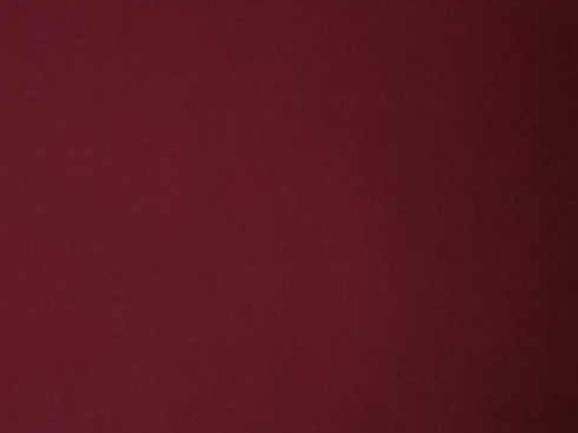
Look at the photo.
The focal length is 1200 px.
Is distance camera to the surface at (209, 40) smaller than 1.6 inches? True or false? False
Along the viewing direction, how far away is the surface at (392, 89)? Roughly 2.9 inches
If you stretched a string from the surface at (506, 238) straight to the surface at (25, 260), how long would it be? Roughly 1.2 inches
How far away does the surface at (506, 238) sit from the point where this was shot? Roughly 3.0 inches
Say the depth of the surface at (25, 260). Roughly 3.2 inches
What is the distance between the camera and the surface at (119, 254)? Roughly 3.1 inches
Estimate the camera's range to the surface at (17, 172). Roughly 3.1 inches
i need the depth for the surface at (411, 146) Roughly 3.0 inches
